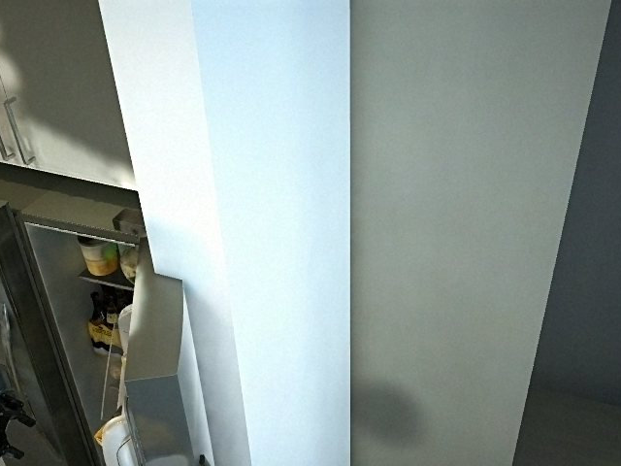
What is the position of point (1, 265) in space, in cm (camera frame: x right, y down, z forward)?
(-86.1, 9.1, 182.4)

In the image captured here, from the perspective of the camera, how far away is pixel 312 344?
6.688 ft

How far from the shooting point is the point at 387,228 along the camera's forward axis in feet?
6.904

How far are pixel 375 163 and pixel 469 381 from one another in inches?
34.04

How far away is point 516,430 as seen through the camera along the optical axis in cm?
234.8

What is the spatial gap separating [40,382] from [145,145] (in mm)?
1126

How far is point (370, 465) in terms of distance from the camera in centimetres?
279.1

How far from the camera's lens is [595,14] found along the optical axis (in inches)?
60.92

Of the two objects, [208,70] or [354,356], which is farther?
[354,356]

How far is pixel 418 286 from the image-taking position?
2.180 metres

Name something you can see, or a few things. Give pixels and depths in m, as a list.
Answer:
- refrigerator door (156,359): 1.254 m

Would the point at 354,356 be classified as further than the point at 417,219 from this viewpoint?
Yes

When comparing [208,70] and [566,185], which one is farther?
[566,185]

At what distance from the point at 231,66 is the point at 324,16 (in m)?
0.466

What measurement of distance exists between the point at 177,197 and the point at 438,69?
82.6 cm

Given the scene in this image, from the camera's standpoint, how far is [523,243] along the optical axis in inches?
76.39

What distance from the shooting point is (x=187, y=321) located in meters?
1.452

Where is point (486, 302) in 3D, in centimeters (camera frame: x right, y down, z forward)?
(55.5, 21.9, 210.5)
